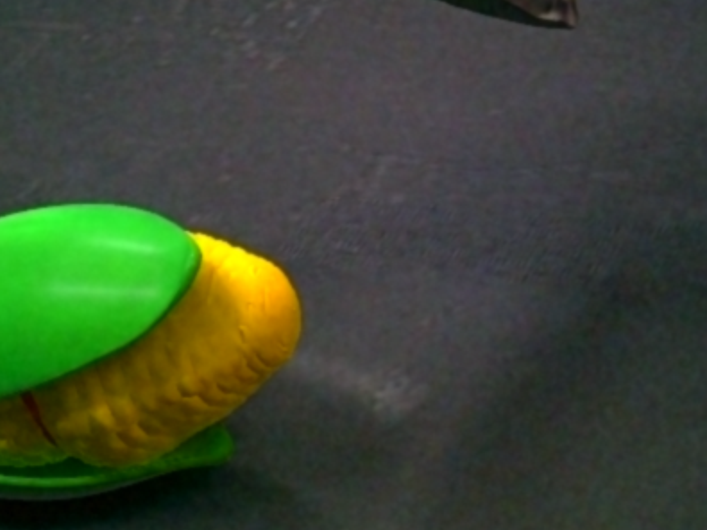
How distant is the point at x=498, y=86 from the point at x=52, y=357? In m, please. 0.150
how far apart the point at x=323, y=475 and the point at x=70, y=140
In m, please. 0.134
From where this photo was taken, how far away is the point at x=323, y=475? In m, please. 0.464
